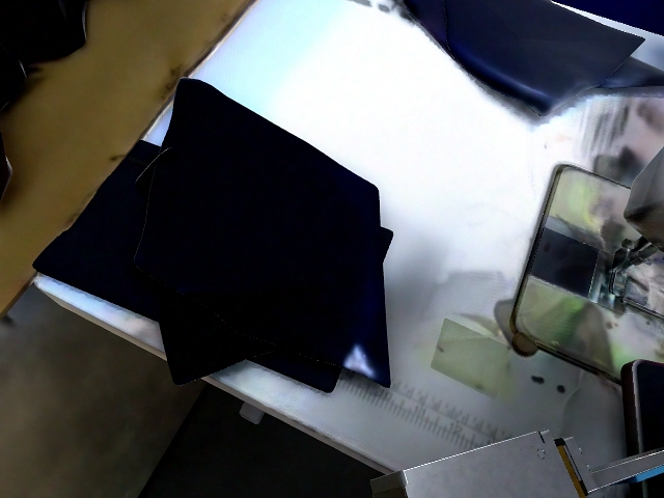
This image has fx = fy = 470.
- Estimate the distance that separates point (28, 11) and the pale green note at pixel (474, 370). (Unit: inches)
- The Euclidean distance from point (28, 11) to the pale green note at pixel (474, 370) measures 19.4 inches.
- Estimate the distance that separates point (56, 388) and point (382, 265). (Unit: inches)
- The Euclidean distance from point (56, 388) to point (382, 265) measures 15.7 inches.
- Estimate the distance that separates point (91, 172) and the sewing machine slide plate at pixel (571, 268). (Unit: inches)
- The Euclidean distance from point (91, 172) to the sewing machine slide plate at pixel (571, 268) measures 15.6 inches.
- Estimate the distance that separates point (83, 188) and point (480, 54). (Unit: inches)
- The Euclidean distance from point (83, 188) to point (480, 54) measures 15.3 inches.
